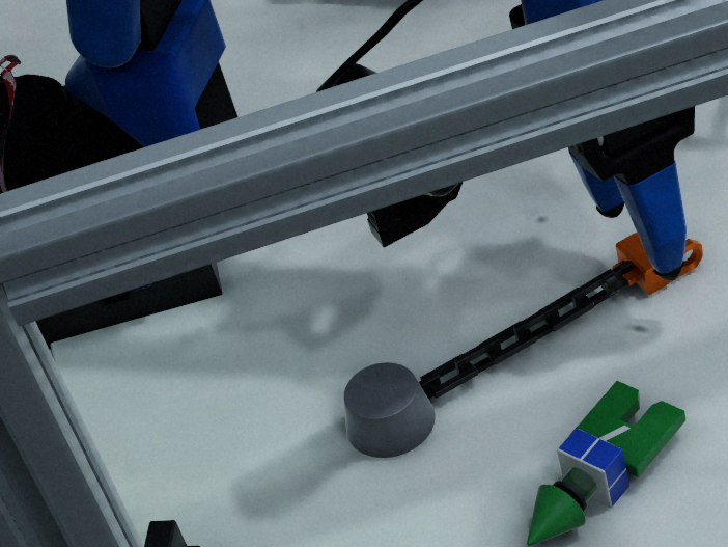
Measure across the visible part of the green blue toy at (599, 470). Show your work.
Physical size ~ 3.0 cm
Endpoints: (564, 441), (624, 492)
Apparent size = sqrt((624 - 564)**2 + (492 - 441)**2) = 79 px
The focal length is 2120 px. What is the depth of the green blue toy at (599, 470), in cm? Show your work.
Distance = focal length * physical size / apparent size = 2120 * 3.0 / 79 = 80.5 cm
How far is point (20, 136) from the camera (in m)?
0.86
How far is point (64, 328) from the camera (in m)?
0.90
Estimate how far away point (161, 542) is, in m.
0.74
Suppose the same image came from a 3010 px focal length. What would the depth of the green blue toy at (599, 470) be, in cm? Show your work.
Distance = focal length * physical size / apparent size = 3010 * 3.0 / 79 = 114.3 cm
